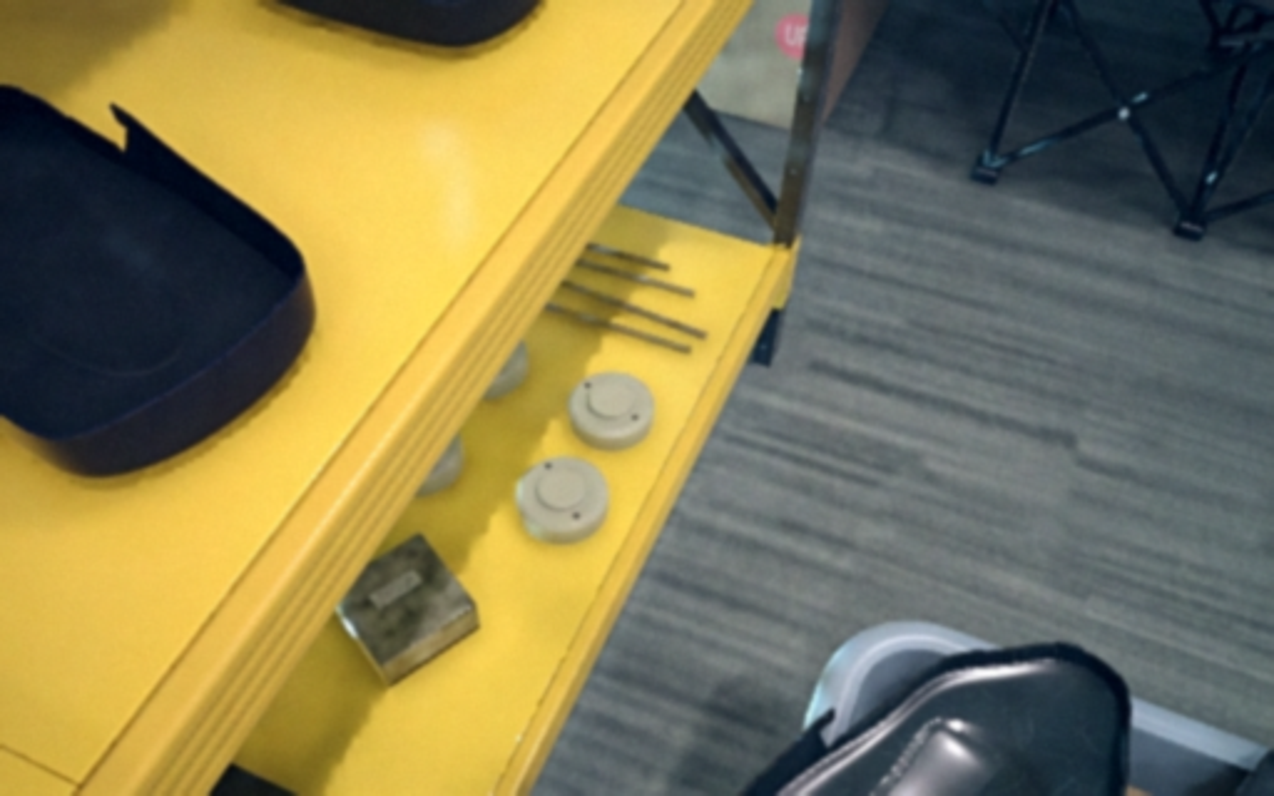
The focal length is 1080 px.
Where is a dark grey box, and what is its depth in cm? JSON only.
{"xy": [409, 610], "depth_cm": 96.8}
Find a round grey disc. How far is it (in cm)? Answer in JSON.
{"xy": [625, 414], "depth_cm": 113.3}
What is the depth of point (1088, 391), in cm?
148.8
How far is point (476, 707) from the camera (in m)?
0.960
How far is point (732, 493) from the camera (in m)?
1.372
